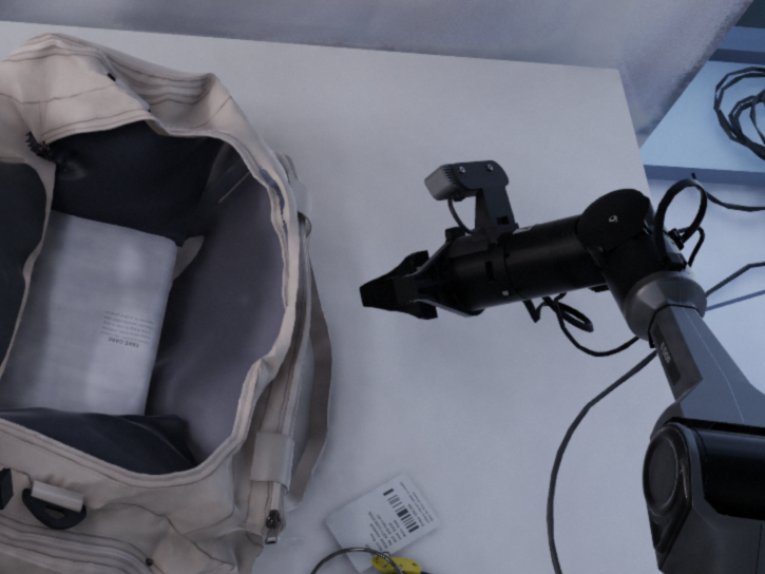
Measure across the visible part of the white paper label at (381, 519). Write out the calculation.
Actual size ~ 5.5 cm
Endpoints: (366, 493), (398, 550)
Apparent size = sqrt((398 - 366)**2 + (550 - 493)**2) = 65 px
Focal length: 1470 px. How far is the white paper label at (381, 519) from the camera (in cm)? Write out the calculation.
Distance from the camera = focal length * actual size / apparent size = 1470 * 5.5 / 65 = 124.4 cm
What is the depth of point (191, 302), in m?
1.313
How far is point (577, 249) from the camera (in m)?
1.107
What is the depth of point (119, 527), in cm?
105.3
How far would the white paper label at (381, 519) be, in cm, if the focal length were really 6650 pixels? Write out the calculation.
Distance from the camera = focal length * actual size / apparent size = 6650 * 5.5 / 65 = 562.7 cm
